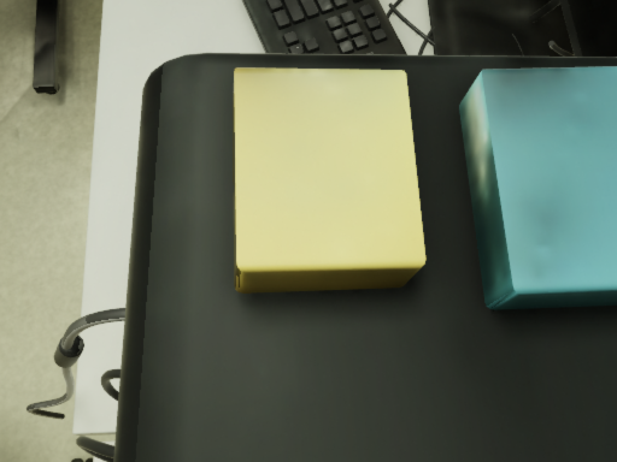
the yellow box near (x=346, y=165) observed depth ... 24.6 cm
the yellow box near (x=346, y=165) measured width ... 6.6 cm
